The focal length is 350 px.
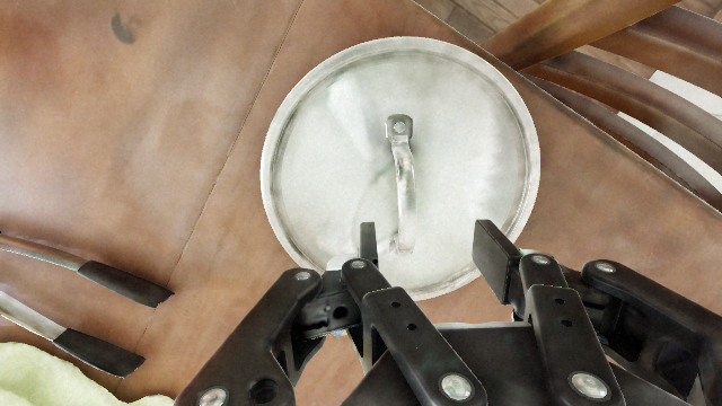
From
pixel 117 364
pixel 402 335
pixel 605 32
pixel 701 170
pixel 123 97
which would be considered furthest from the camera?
pixel 701 170

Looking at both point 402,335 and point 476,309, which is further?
point 476,309

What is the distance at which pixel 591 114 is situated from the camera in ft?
1.325

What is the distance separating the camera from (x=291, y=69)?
0.838ft

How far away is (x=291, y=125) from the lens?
23.1 cm

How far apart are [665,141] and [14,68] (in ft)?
3.767

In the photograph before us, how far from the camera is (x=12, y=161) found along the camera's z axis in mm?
276

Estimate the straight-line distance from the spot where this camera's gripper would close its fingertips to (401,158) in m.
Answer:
0.054

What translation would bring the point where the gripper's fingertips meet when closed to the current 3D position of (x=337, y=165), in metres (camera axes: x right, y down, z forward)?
(-0.045, -0.041, 0.066)

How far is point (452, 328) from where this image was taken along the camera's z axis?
0.094m

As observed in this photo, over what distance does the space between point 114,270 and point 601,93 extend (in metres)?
0.458

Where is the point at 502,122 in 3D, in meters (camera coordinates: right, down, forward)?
(0.092, -0.052, 0.230)

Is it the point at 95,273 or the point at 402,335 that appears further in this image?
the point at 95,273

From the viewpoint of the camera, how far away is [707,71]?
225mm

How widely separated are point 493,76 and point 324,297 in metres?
0.175

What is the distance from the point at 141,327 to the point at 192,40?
10.26 inches

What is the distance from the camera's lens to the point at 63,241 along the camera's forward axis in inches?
11.81

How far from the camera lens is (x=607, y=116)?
0.405 meters

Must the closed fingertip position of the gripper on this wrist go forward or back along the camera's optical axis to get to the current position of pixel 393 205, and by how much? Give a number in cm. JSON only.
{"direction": "forward", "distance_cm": 7.4}

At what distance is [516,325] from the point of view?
0.312 ft

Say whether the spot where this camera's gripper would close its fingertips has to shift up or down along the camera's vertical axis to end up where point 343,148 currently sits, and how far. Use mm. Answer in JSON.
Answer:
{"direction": "up", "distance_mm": 52}

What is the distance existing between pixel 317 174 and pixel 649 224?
28.4cm

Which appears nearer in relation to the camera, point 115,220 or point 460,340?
point 460,340

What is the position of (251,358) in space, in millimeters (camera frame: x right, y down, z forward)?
(-25, 36, 81)

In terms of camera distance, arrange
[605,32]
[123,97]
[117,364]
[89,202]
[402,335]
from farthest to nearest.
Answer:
[117,364] → [89,202] → [123,97] → [605,32] → [402,335]

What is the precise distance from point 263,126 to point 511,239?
0.204 m

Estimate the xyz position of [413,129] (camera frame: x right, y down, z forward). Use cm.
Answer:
(3.4, -4.7, 22.6)
